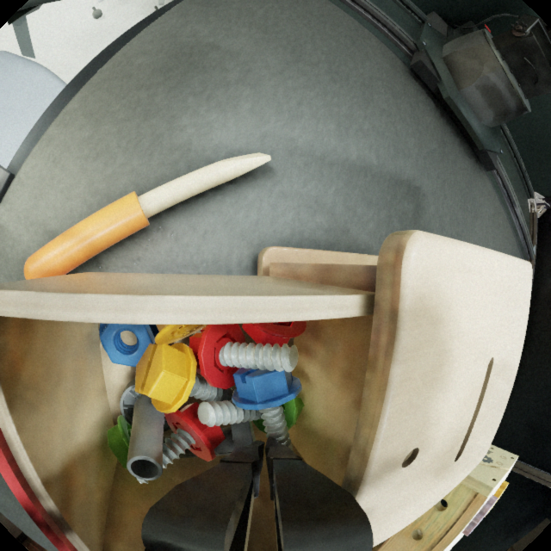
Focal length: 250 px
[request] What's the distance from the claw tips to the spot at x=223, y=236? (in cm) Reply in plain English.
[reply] Close to 11.5 centimetres.
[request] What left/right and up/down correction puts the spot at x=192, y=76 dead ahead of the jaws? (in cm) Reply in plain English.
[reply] I'd say 5.0 centimetres to the left and 21.4 centimetres up.
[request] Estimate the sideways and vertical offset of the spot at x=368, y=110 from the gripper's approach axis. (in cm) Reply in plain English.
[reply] To line the gripper up with the spot at x=368, y=110 in its own frame, it should move 8.6 centimetres to the right and 22.4 centimetres up.
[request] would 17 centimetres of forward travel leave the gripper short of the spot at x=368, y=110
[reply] no
